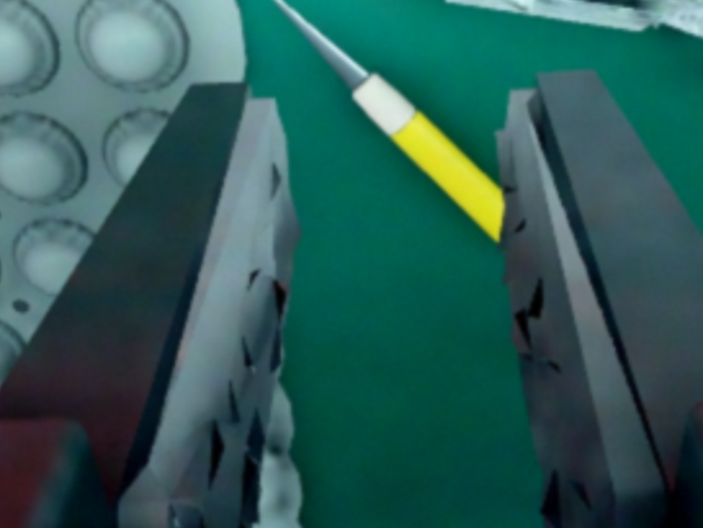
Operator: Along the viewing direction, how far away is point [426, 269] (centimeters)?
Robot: From the viewpoint of this photo, point [426, 269] is 19.2 centimeters away.
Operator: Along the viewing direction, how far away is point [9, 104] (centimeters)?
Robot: From the viewpoint of this photo, point [9, 104] is 17.2 centimeters away.
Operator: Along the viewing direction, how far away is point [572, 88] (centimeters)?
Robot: From the viewpoint of this photo, point [572, 88] is 6.4 centimeters away.
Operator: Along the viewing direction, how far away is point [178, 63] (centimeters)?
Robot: From the viewpoint of this photo, point [178, 63] is 16.4 centimeters away.
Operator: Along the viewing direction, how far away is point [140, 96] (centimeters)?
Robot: From the viewpoint of this photo, point [140, 96] is 17.0 centimeters away.
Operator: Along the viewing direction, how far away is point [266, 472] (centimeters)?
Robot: From the viewpoint of this photo, point [266, 472] is 22.6 centimeters away.
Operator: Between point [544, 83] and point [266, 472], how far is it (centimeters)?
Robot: The distance from point [266, 472] to point [544, 83] is 17.7 centimeters.
